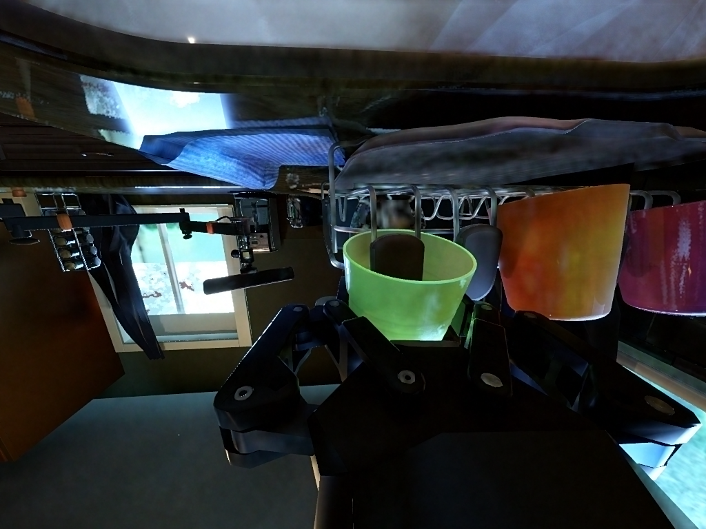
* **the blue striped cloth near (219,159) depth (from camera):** 237 millimetres
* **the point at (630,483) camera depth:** 30 millimetres
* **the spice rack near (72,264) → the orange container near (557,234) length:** 1787 millimetres
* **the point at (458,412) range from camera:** 67 millimetres
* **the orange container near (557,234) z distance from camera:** 137 millimetres
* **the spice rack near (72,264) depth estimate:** 1094 millimetres
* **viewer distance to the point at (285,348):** 90 millimetres
